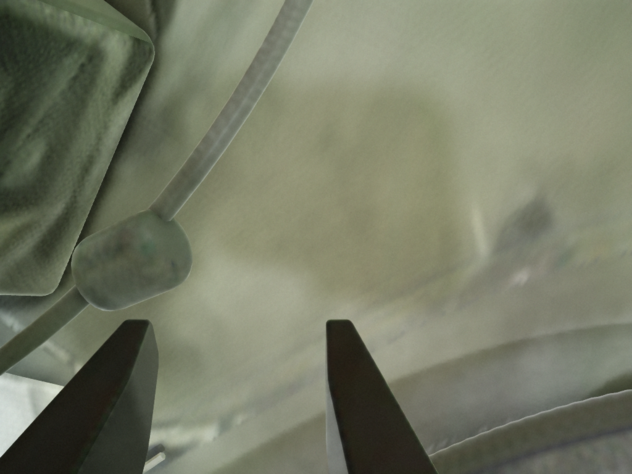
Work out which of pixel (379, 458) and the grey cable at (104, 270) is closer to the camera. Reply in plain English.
That would be pixel (379, 458).

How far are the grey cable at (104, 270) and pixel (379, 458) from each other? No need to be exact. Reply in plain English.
Around 9 centimetres, point to point.

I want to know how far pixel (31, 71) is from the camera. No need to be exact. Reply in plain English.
I'd estimate 21 centimetres.

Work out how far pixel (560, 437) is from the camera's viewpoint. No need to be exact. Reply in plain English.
Its depth is about 19 centimetres.

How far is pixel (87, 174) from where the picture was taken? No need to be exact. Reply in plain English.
It's about 25 centimetres away.

